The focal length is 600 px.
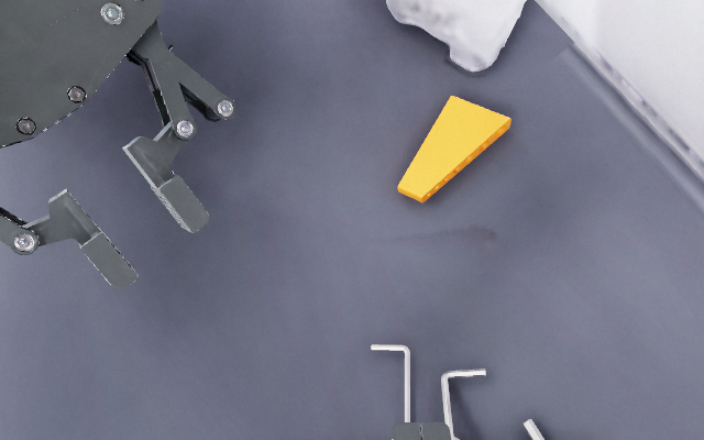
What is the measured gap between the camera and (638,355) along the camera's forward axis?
0.248m

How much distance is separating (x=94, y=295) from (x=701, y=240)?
0.935 feet

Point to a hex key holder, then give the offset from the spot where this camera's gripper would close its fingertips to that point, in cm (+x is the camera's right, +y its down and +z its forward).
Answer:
(447, 141), offset (2.7, -10.3, 11.9)

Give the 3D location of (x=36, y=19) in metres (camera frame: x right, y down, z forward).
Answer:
(-0.086, -0.055, 0.164)

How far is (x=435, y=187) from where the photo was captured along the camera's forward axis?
0.940 ft

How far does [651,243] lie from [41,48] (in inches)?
9.78

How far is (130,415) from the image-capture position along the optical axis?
0.269 m

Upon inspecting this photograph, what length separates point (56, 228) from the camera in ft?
0.582

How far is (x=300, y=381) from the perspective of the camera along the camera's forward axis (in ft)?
0.866

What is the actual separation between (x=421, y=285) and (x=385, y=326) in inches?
0.99

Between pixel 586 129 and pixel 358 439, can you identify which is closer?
pixel 358 439

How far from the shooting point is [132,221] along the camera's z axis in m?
0.310

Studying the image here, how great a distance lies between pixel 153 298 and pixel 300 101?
0.421ft

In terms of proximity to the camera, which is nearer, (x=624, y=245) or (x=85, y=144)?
(x=624, y=245)

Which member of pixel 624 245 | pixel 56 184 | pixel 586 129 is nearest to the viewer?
pixel 624 245

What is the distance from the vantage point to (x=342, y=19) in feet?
1.135

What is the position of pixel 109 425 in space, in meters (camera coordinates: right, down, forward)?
(-0.109, 0.092, 0.268)

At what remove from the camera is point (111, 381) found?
0.277 m
